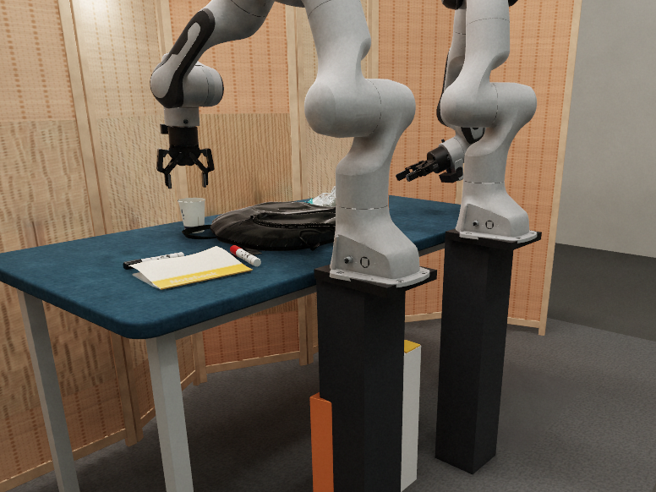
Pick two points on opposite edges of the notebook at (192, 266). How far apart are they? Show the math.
Physical span ≈ 21.6 cm
Edges: (137, 278), (235, 258)
Span in pixels = √((235 - 137)² + (278 - 258)²) = 100 px
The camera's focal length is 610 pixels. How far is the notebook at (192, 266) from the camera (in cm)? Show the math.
Depth = focal length · physical span / span in pixels = 610 · 21.6 / 100 = 131.8 cm
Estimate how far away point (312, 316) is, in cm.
255.3
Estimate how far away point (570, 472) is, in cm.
186.5
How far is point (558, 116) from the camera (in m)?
2.584
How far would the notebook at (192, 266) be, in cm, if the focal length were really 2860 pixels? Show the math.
Depth = focal length · physical span / span in pixels = 2860 · 21.6 / 100 = 617.8 cm
